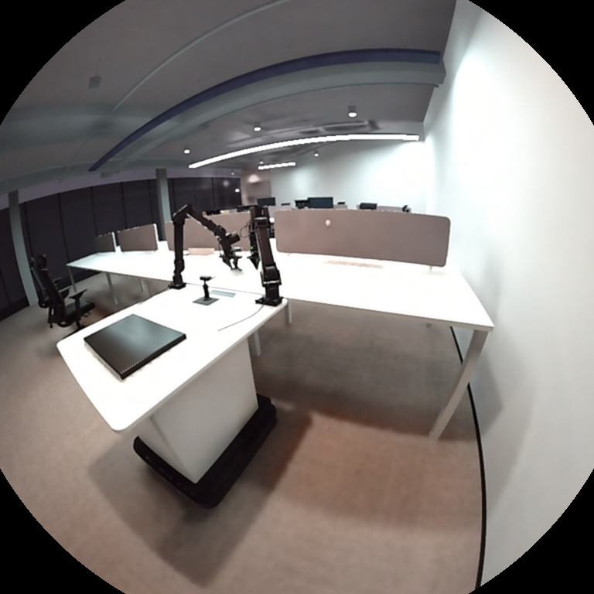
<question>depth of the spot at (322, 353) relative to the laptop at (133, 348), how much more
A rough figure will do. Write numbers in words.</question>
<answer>One hundred twenty-six centimetres</answer>
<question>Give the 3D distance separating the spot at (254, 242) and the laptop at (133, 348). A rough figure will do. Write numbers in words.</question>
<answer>Eighty-six centimetres</answer>
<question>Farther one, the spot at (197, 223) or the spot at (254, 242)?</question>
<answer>The spot at (197, 223)</answer>
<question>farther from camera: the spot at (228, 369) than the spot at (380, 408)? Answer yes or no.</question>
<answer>No</answer>
